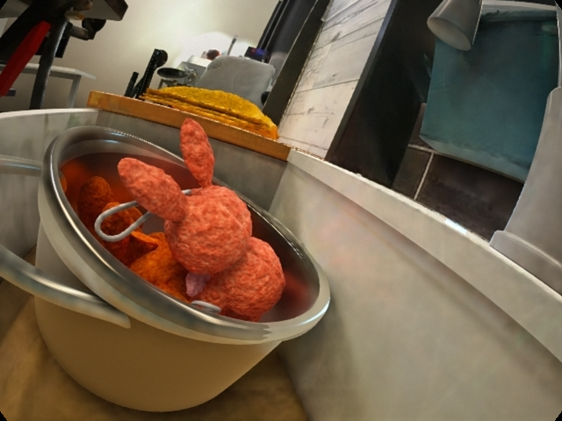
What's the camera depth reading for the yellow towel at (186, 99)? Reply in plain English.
Along the camera's viewing axis, the yellow towel at (186, 99) is 9.6 inches out.

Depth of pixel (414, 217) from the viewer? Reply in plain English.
Measured from the camera, pixel (414, 217) is 2.7 inches away.

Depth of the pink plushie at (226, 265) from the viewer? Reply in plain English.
The z-distance from the camera to the pink plushie at (226, 265) is 3.3 inches.

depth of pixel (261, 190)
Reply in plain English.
From the lens, pixel (261, 190) is about 7.3 inches away.

